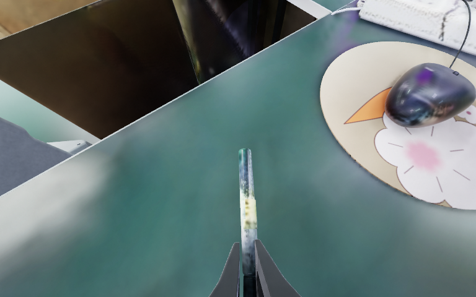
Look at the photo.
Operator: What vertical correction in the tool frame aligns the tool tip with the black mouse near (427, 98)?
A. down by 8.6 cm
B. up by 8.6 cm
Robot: B.
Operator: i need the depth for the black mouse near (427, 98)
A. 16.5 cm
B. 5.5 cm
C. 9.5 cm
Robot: A.
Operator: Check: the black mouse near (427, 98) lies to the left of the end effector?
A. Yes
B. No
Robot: B.
